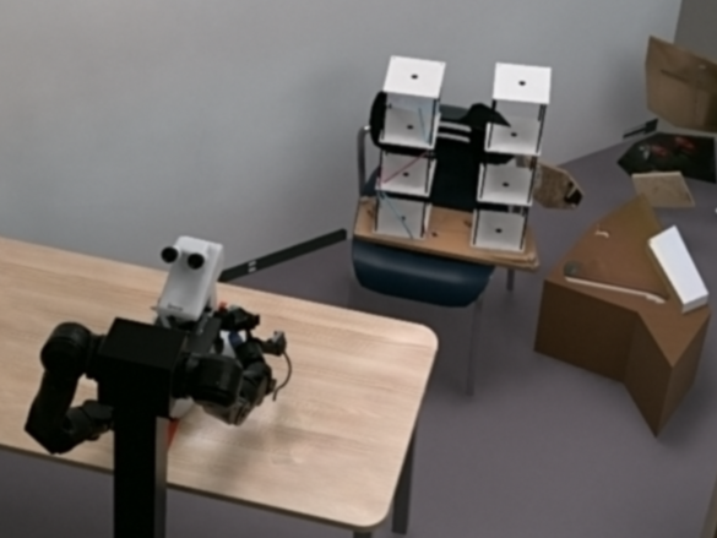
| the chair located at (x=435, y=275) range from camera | 4.92 m |
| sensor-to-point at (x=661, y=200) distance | 5.44 m |
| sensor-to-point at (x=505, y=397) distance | 5.18 m |
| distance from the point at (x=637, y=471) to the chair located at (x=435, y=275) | 0.77 m |
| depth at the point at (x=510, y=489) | 4.96 m |
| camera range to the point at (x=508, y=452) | 5.04 m |
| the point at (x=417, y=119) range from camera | 4.83 m |
